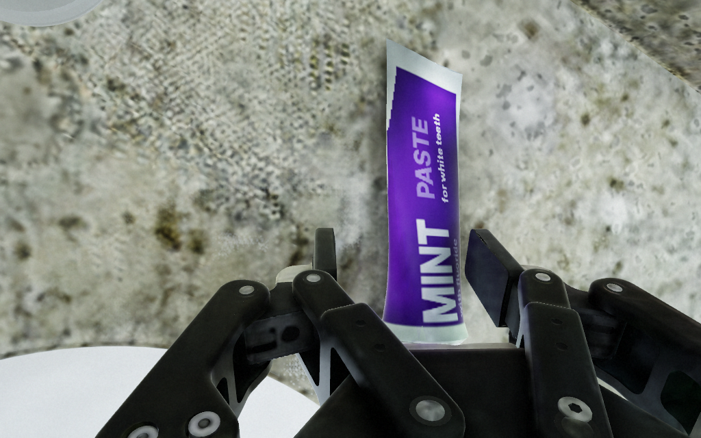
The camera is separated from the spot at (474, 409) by 81 millimetres.
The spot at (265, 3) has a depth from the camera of 177 millimetres.
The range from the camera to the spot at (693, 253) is 233 millimetres.
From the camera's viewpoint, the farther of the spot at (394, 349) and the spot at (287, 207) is the spot at (287, 207).
